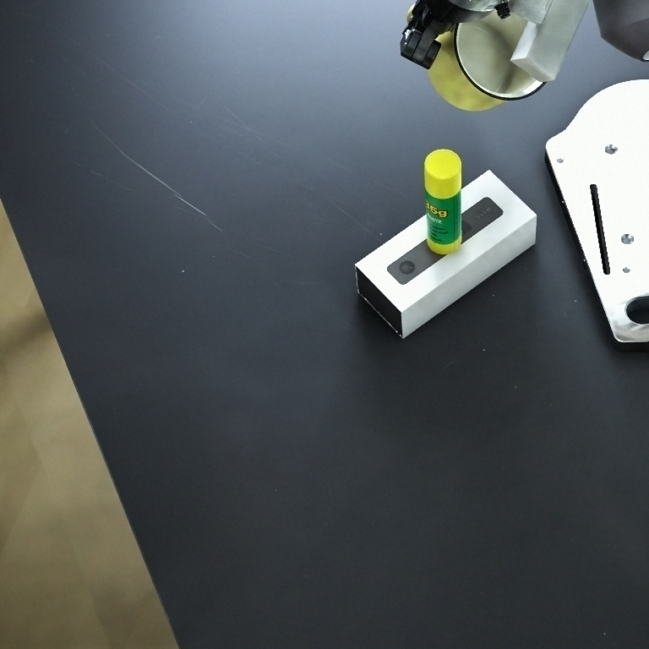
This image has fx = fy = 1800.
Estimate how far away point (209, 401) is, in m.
1.554
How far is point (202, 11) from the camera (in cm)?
178.0
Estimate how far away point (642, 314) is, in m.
1.569
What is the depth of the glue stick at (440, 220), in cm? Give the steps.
True size ≈ 2.9 cm
Opposite edges: (426, 221), (461, 220)
Apparent size = √((461 − 426)² + (221 − 220)²) = 35 px
Depth = focal length × true size ÷ apparent size = 1800 × 2.9 ÷ 35 = 149.1 cm
